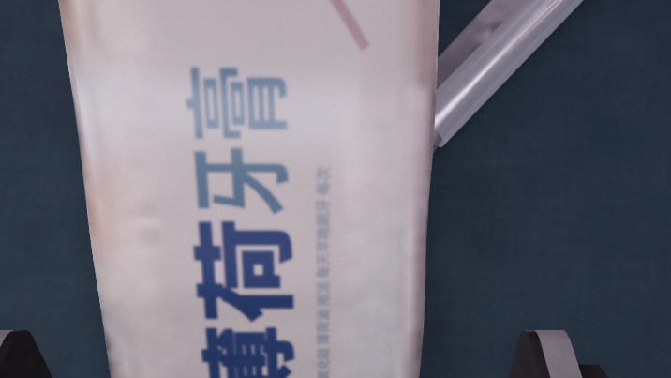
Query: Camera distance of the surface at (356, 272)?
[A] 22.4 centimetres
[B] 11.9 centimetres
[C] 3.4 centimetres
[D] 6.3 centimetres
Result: B
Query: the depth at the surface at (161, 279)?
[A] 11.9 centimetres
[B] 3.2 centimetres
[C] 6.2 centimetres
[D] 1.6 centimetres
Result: A
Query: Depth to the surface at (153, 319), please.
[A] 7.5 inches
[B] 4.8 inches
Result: B
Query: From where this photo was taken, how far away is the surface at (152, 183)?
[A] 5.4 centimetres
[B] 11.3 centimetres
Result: B
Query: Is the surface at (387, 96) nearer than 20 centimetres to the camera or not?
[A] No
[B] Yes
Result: B
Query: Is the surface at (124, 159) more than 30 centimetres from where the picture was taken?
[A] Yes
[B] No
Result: B
